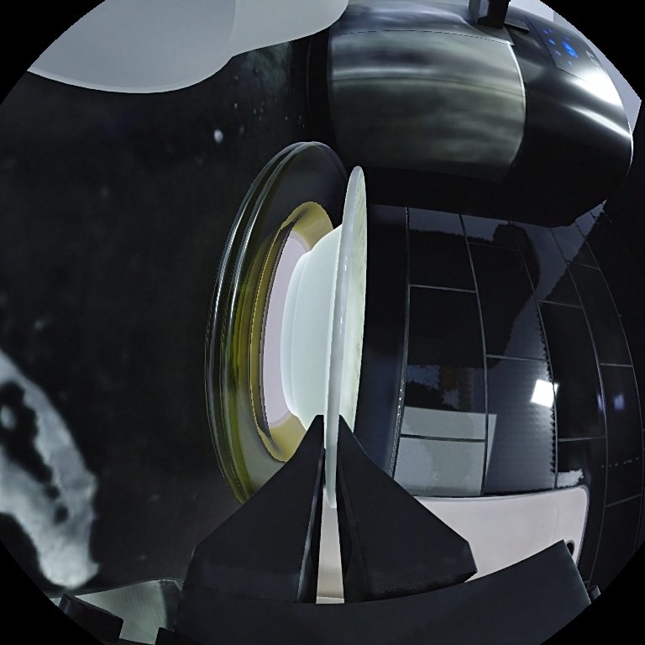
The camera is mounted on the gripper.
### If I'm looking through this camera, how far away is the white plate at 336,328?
About 73 millimeters

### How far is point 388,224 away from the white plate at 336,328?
About 401 millimeters

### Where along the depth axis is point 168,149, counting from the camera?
About 71 millimeters

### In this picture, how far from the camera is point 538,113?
About 120 millimeters

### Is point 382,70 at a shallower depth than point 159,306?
No

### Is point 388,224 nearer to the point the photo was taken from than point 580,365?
No

